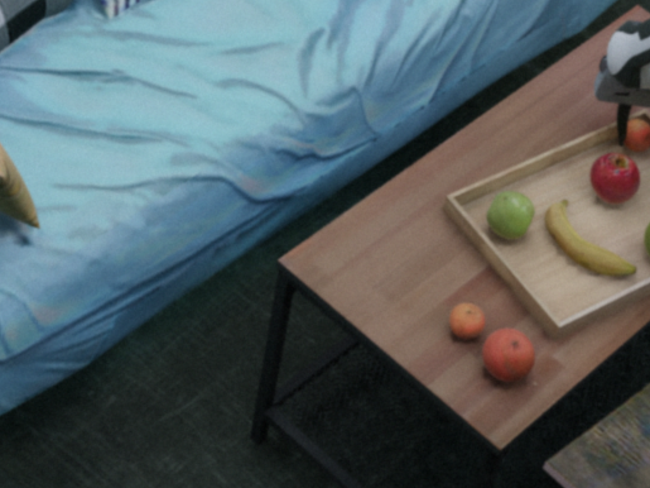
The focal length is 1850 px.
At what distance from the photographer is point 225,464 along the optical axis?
3120 millimetres

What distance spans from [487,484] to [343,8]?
91.7 cm

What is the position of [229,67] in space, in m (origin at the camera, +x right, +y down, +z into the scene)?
(-0.158, -0.290, 3.057)

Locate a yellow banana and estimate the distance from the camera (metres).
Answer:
(588, 250), 2.832 metres

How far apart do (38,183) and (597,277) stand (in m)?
0.869

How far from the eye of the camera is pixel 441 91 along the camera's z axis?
335.8 centimetres

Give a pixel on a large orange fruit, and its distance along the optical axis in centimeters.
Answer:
(504, 348), 265.3 centimeters

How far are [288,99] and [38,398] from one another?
2.186ft

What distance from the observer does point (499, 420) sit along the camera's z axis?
2654 mm

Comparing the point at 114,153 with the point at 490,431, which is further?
the point at 114,153

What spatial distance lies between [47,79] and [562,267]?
87.6cm

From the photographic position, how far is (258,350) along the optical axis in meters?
3.279

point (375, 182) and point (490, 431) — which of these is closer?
point (490, 431)

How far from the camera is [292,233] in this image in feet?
11.359

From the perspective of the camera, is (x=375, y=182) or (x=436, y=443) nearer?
(x=436, y=443)

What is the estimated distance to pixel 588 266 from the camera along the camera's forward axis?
2837 mm

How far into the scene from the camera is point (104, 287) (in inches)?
113.93

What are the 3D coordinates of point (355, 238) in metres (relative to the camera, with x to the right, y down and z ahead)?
(0.046, -0.009, 2.837)

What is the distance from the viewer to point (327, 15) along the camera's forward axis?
3164 mm
